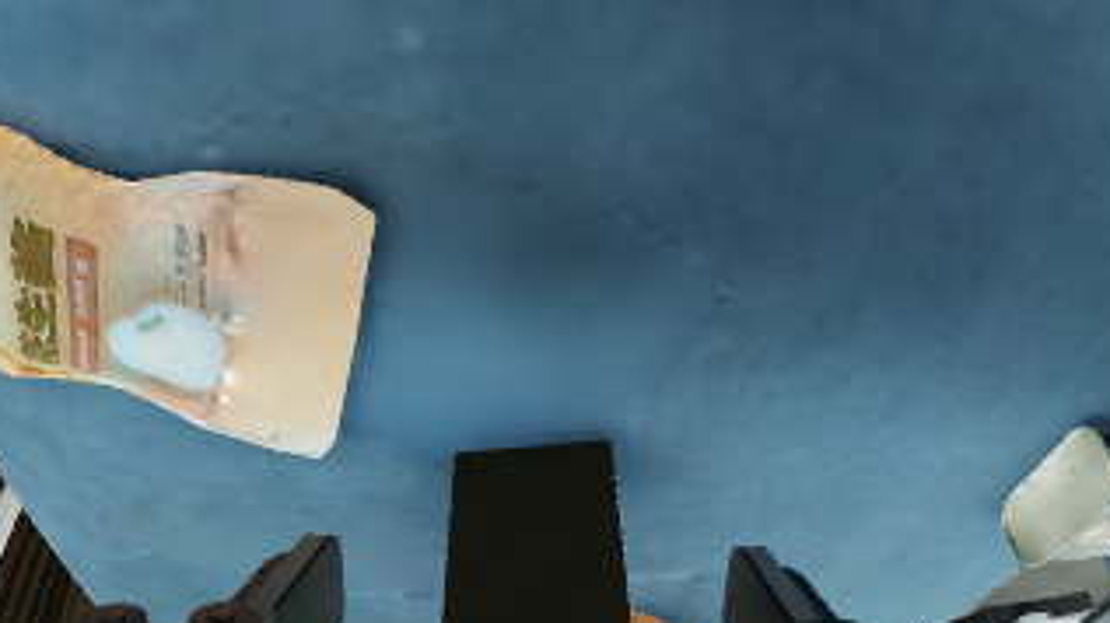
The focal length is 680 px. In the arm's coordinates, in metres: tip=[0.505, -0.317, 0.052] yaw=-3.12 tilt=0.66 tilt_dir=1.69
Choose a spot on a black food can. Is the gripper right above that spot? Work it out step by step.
Black food can: at (1066, 488)
Where the gripper would land: (519, 289)
Offset right in the image ≈ 0.310 m
Offset up in the image ≈ -0.124 m
Image right, in the arm's axes = (cos(yaw), sin(yaw)) = (cos(-3.12), sin(-3.12)) = (-1.000, -0.022)
Image up, in the arm's axes = (-sin(yaw), cos(yaw)) = (0.022, -1.000)
Move = offset right × image right + offset up × image up = 0.310 × (-1.000, -0.022) + (-0.124) × (0.022, -1.000) = (-0.313, 0.117) m
Goal = tip + move = (0.505, -0.317) + (-0.313, 0.117) = (0.192, -0.200) m
Length of the move = √((-0.313)² + 0.117²) = 0.334 m
Lined up (within 0.02 m)? 0.334 ≥ 0.02, so no
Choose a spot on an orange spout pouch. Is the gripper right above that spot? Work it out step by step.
Orange spout pouch: at (26, 295)
Where the gripper would land: (519, 289)
Offset right in the image ≈ -0.157 m
Offset up in the image ≈ 0.027 m
Image right, in the arm's axes = (cos(yaw), sin(yaw)) = (cos(-3.12), sin(-3.12)) = (-1.000, -0.022)
Image up, in the arm's axes = (-sin(yaw), cos(yaw)) = (0.022, -1.000)
Move = offset right × image right + offset up × image up = -0.157 × (-1.000, -0.022) + 0.027 × (0.022, -1.000) = (0.158, -0.024) m
Goal = tip + move = (0.505, -0.317) + (0.158, -0.024) = (0.663, -0.341) m
Length of the move = √(0.158² + (-0.024)²) = 0.160 m
Lined up (within 0.02 m)? 0.160 ≥ 0.02, so no
